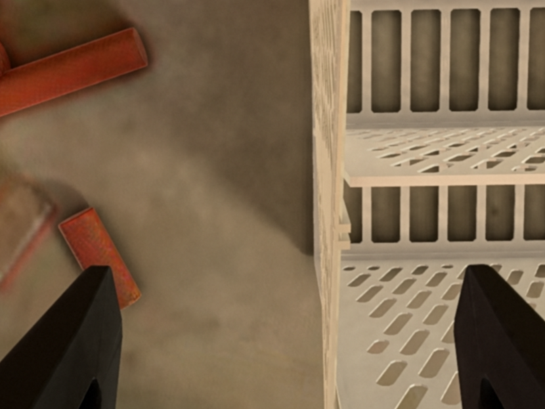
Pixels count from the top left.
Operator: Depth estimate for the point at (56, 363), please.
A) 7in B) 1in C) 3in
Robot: C
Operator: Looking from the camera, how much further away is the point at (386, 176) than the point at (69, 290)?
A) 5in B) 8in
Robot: A
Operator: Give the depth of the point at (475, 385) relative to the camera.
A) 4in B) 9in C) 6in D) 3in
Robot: A
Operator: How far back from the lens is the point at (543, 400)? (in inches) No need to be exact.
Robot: 3in
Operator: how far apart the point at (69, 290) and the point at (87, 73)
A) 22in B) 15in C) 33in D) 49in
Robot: B
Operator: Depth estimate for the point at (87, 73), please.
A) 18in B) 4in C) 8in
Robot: A
